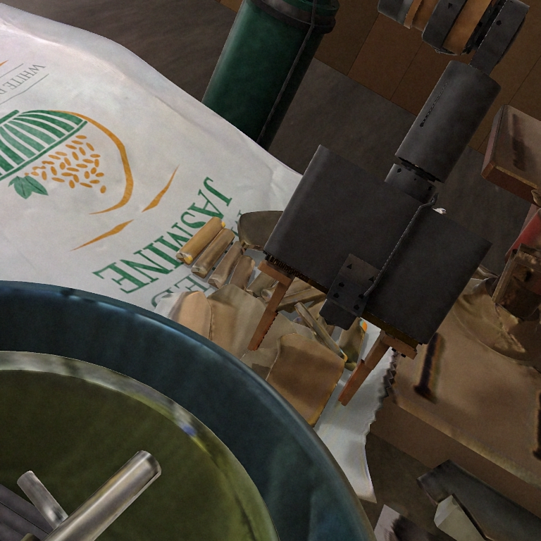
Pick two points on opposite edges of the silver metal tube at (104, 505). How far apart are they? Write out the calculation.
True size ≈ 1.5 cm
Endpoints: (93, 493), (116, 518)
Size in pixels = √((116 − 93)² + (518 − 493)²) = 34 px
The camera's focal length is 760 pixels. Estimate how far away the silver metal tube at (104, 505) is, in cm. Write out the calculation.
Depth = focal length × true size ÷ size in pixels = 760 × 1.5 ÷ 34 = 33.5 cm
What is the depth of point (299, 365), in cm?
60.3
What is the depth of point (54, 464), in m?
0.40
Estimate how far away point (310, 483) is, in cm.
44.7
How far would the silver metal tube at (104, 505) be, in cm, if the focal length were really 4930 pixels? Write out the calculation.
Depth = focal length × true size ÷ size in pixels = 4930 × 1.5 ÷ 34 = 217.5 cm
